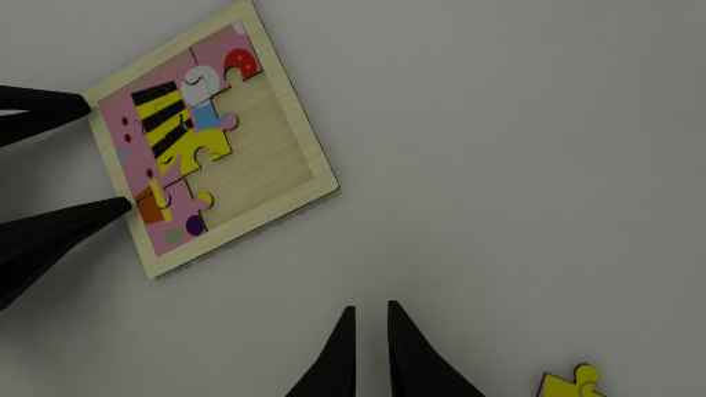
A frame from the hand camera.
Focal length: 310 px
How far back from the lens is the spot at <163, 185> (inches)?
About 6.2 in from the camera.
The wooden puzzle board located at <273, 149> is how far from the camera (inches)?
5.9 in or so.
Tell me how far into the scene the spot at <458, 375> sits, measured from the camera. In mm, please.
It's 63 mm away.
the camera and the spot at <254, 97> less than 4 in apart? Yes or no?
No
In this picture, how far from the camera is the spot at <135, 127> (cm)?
Maybe 16.1 cm.
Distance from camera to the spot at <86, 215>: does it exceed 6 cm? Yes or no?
Yes
